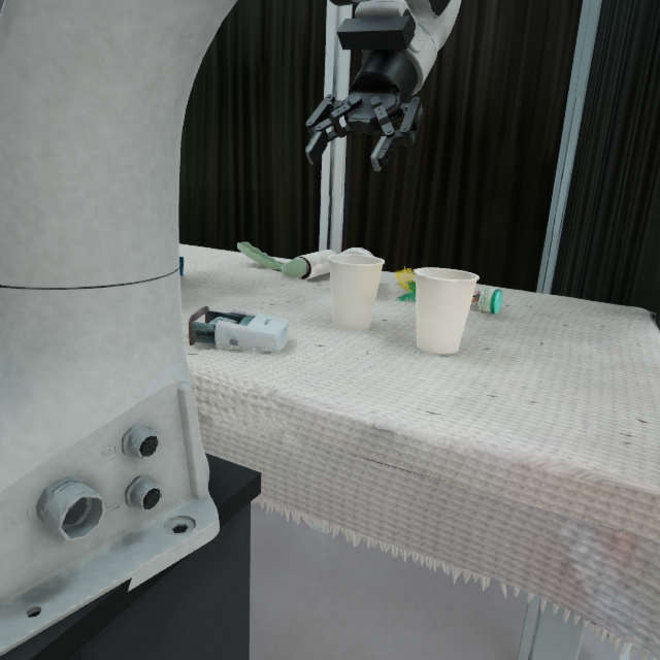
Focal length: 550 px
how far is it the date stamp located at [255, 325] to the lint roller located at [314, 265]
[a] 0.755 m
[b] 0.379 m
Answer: b
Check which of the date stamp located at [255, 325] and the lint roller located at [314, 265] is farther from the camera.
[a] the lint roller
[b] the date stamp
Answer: a
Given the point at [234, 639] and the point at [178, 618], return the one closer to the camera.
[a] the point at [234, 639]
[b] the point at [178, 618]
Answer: b
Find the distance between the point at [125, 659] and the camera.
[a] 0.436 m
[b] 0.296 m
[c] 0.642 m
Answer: b
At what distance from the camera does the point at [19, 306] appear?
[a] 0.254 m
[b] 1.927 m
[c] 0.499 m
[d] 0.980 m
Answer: a
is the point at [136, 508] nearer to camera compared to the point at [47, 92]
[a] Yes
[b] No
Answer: b
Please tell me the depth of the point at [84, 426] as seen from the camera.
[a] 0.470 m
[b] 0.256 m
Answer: b
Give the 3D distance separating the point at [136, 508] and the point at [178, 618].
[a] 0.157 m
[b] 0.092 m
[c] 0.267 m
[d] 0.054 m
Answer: b
